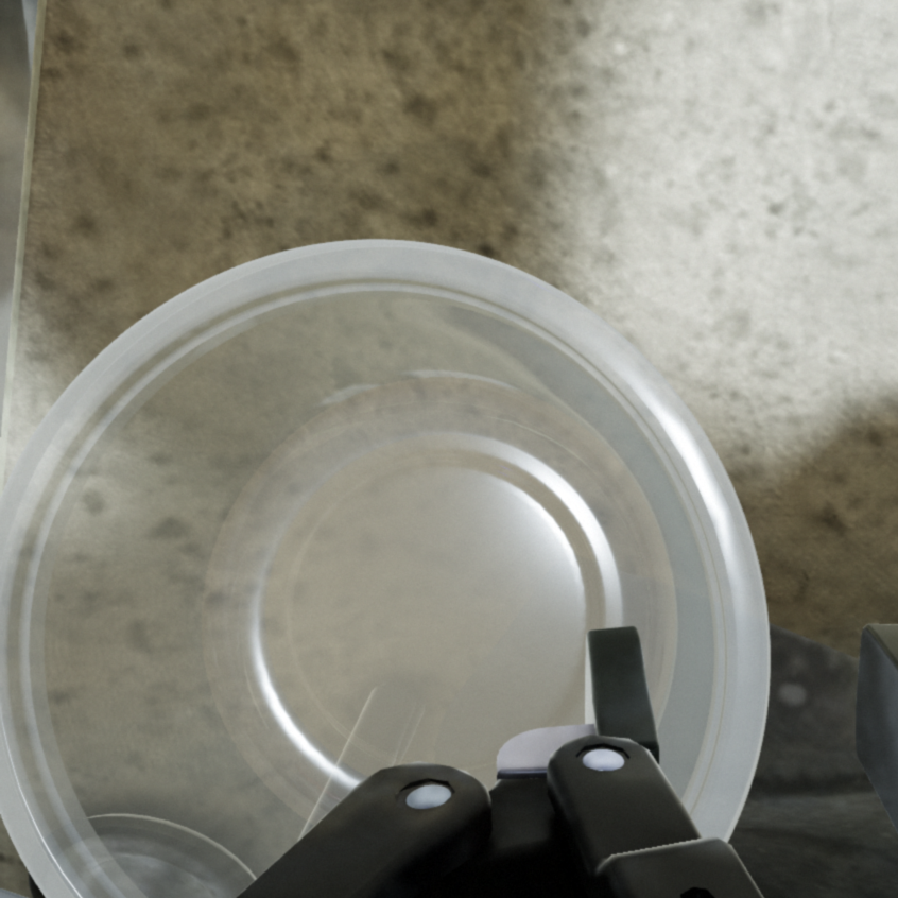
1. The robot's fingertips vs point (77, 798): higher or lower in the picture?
Higher
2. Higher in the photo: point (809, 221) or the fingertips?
Point (809, 221)
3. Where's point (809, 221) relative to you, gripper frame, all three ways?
2.7cm right; 6.5cm up; 8.4cm forward
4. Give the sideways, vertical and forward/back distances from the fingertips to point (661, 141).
0.4cm left; 8.1cm up; 8.6cm forward
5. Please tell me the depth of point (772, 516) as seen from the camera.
Approximately 26.7cm
